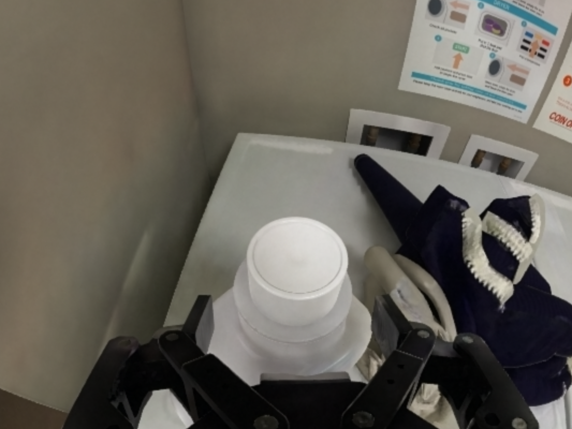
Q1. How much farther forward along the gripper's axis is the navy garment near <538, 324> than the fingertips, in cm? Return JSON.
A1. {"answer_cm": 8.9}

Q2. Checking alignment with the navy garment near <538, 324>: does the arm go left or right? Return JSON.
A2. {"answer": "right"}

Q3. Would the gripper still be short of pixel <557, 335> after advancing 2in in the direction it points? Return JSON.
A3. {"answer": true}

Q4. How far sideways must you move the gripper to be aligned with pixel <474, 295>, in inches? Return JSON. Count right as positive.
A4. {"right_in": 9.3}

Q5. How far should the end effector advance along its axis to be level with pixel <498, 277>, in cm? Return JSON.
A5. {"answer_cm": 12.6}

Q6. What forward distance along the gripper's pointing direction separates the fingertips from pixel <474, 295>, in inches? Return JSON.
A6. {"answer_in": 5.6}

